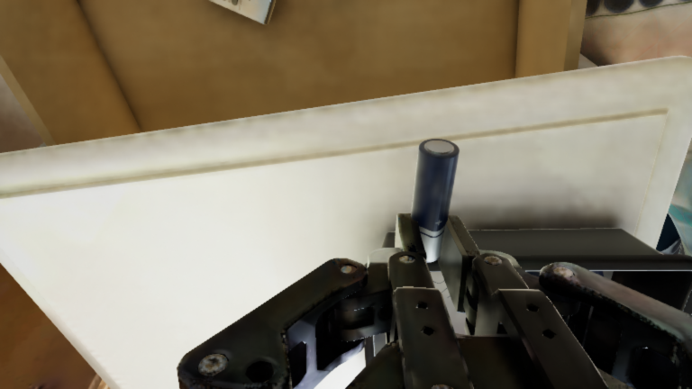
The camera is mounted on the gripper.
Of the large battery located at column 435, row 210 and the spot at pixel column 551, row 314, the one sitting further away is the large battery located at column 435, row 210.
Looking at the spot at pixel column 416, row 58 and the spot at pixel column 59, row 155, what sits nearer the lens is the spot at pixel column 59, row 155.
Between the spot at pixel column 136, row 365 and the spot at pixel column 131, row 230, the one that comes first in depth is the spot at pixel column 131, row 230.
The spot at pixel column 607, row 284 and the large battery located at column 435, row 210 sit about 6 cm from each other.
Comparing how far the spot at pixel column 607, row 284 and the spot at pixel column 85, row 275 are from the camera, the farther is the spot at pixel column 85, row 275.
